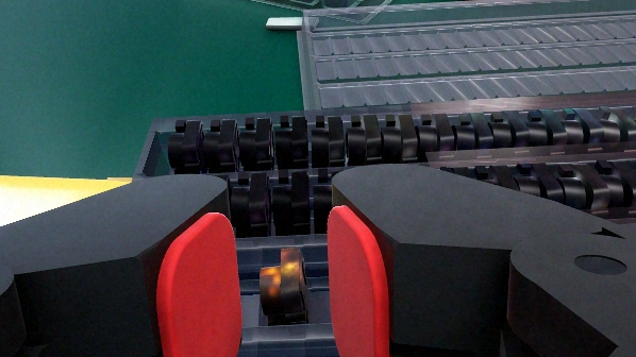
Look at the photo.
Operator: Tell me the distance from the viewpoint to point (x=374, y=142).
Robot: 8.2 in
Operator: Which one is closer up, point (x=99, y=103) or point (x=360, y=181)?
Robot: point (x=360, y=181)
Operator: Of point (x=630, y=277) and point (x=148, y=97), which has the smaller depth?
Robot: point (x=630, y=277)
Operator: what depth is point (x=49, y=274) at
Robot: 3.1 in
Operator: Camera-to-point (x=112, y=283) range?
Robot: 3.2 in
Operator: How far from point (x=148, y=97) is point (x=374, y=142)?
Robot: 8.9 in
